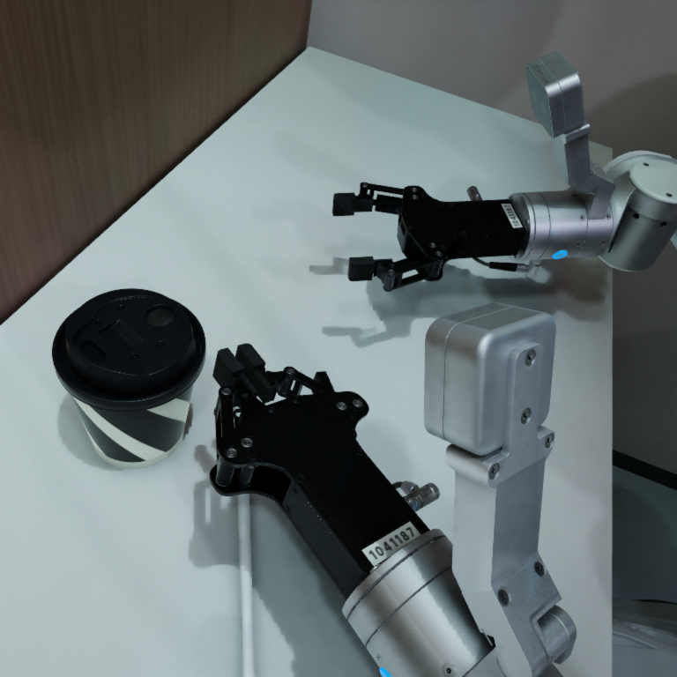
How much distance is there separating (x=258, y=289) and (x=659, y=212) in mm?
347

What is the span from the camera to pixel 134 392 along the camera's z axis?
1.137 feet

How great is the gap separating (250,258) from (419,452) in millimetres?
254

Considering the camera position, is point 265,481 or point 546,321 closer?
point 546,321

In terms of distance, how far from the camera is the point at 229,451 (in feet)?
0.92

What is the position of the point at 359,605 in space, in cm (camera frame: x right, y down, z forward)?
(0.9, 11.0, 24.8)

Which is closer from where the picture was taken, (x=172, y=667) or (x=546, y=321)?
(x=546, y=321)

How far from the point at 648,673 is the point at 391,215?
25.65 inches

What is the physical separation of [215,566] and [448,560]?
0.19 metres

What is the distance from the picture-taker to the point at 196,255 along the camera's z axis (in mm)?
578

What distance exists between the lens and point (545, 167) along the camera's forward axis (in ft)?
2.72

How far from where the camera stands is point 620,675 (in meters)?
0.74

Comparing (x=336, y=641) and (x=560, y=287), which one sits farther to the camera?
(x=560, y=287)

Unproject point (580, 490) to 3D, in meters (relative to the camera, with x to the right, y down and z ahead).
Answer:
(0.190, 0.119, 0.473)

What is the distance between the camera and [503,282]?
0.64 m

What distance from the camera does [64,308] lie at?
0.50 m

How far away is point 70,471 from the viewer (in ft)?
1.34

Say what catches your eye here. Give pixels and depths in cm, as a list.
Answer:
- long thin white tube (242,539): 38.9 cm
